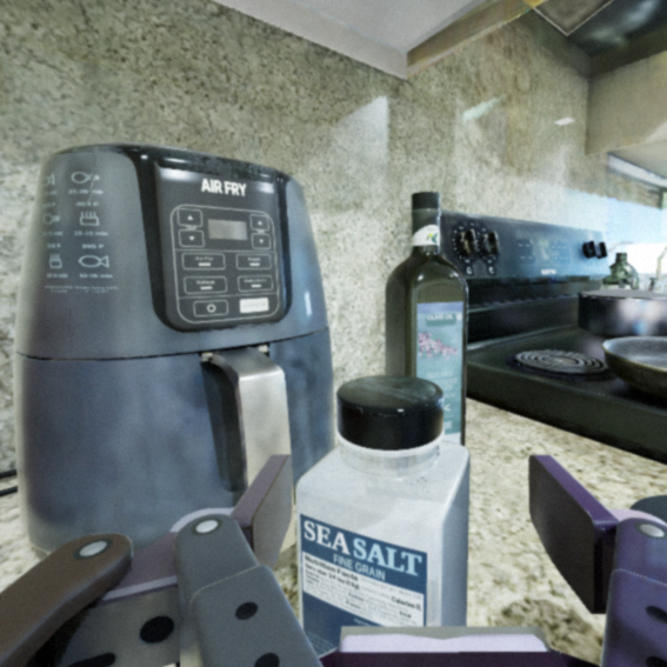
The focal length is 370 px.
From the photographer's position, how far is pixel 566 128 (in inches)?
38.91

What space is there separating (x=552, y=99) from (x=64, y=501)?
128.5 centimetres

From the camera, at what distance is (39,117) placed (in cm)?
43.7

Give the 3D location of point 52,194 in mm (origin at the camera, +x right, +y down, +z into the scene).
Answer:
(-191, -99, 280)

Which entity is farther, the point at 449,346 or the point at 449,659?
the point at 449,346

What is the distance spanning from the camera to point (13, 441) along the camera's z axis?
18.81 inches

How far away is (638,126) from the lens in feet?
3.06

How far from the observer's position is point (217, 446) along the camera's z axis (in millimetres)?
308

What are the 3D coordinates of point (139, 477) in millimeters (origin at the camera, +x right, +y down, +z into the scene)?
(-129, 96, 285)

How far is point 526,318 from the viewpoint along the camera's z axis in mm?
853

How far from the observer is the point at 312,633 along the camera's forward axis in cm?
19.5

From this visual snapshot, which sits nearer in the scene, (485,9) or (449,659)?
(449,659)

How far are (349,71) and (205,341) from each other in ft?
1.89

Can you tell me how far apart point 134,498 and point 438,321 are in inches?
11.14

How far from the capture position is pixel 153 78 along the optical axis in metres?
0.48

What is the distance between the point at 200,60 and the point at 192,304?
0.42 meters

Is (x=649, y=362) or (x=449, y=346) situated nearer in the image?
(x=449, y=346)
